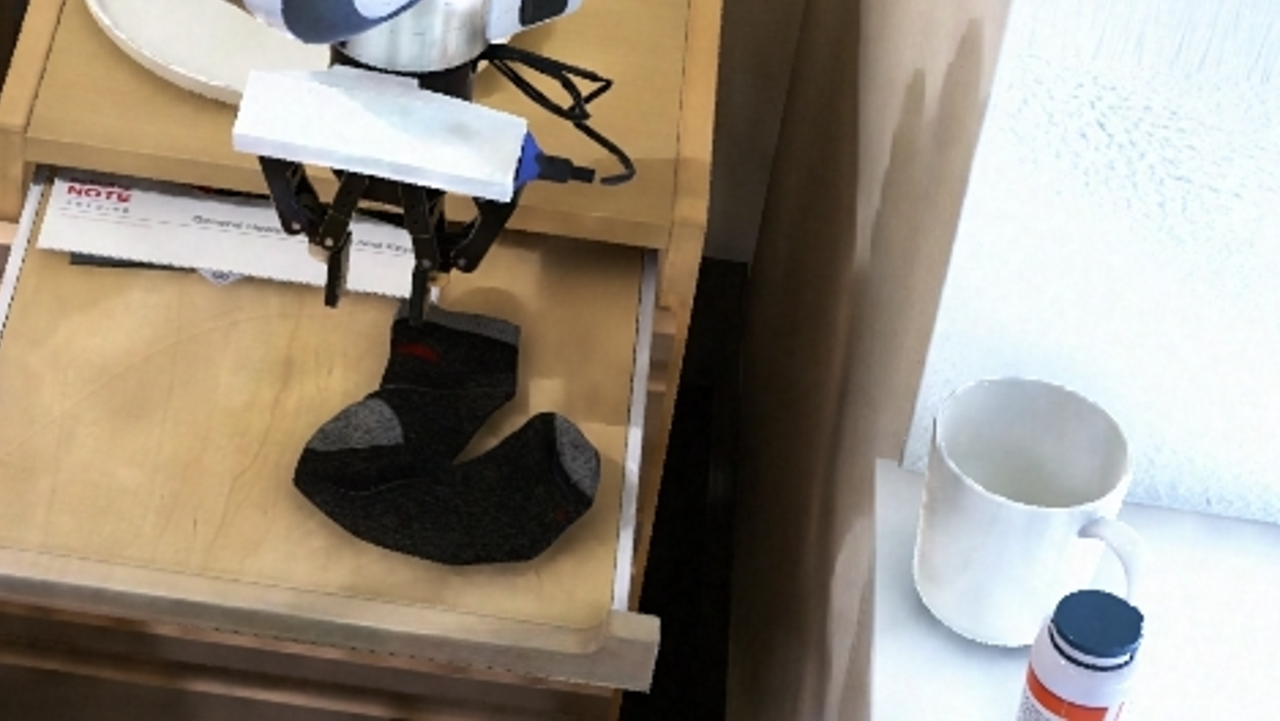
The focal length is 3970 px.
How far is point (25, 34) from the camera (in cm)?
223.1
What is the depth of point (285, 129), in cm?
188.5
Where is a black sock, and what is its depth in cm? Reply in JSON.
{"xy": [470, 512], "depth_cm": 200.2}
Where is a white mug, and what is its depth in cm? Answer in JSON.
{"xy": [1002, 451], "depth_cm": 187.7}
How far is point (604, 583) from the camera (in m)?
1.981
